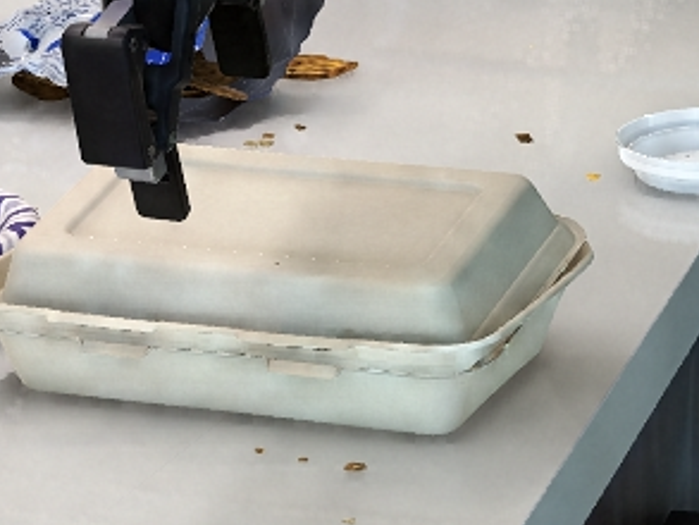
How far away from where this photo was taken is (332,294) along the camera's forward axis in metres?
1.615

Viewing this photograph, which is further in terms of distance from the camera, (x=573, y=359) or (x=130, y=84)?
(x=573, y=359)

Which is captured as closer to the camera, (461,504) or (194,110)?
(461,504)

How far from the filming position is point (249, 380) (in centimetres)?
163.8

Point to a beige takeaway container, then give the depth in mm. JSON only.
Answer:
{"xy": [373, 270], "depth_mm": 1617}

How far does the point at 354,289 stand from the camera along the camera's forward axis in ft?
5.288

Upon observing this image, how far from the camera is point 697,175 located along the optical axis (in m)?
1.896

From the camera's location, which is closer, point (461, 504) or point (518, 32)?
point (461, 504)

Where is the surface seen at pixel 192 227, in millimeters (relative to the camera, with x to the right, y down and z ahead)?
(-65, -14, 1675)

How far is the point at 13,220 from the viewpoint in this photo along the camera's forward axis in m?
1.783

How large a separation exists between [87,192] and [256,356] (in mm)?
133

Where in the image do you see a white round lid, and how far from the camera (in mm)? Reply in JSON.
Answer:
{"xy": [693, 149], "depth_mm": 1974}

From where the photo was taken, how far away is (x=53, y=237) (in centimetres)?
167.4

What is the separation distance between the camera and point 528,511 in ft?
5.057

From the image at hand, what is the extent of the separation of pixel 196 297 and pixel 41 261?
7.1cm

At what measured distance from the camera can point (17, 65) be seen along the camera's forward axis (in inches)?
81.57

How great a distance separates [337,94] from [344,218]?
1.437 feet

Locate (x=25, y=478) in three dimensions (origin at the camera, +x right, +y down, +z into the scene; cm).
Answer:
(-12.7, 8.5, 159.7)

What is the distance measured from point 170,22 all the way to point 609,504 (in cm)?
31.4
